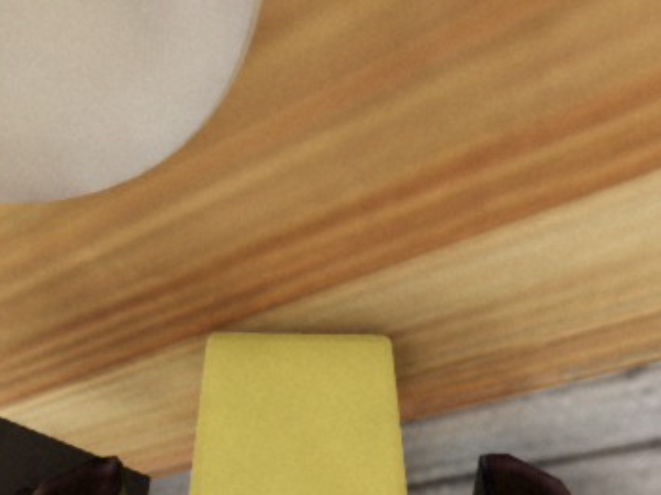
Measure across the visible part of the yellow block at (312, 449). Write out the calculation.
Physical size ≈ 3.0 cm
Endpoints: (194, 447), (403, 451)
Apparent size = sqrt((403 - 194)^2 + (451 - 447)^2) = 209 px
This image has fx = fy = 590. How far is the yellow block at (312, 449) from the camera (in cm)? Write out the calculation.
Distance from the camera = focal length * physical size / apparent size = 590 * 3.0 / 209 = 8.5 cm
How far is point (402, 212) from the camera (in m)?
0.074
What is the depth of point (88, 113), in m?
0.025
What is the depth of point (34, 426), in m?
0.127
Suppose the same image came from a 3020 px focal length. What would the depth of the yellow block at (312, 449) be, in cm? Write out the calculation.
Distance from the camera = focal length * physical size / apparent size = 3020 * 3.0 / 209 = 43.3 cm
